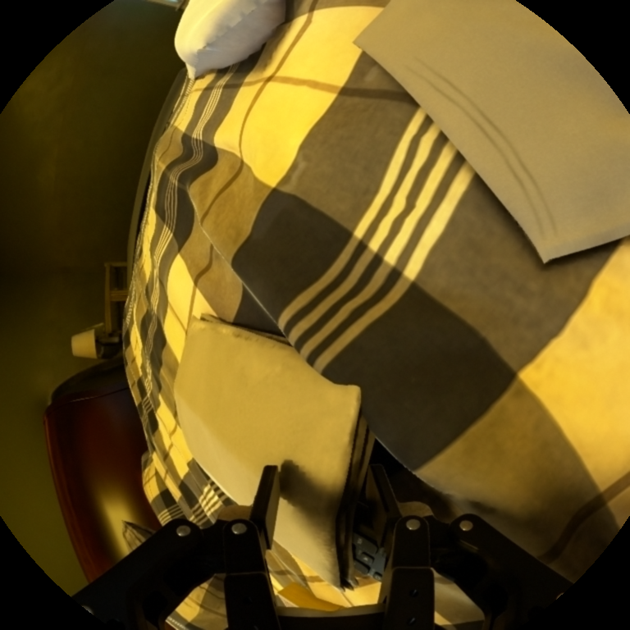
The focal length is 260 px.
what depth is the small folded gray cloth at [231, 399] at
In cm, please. 15.2
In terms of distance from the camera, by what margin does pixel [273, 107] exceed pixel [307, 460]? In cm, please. 3.6
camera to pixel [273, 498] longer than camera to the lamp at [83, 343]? nope
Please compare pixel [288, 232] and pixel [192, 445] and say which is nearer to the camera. pixel [288, 232]
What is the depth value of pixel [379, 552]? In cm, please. 8.7
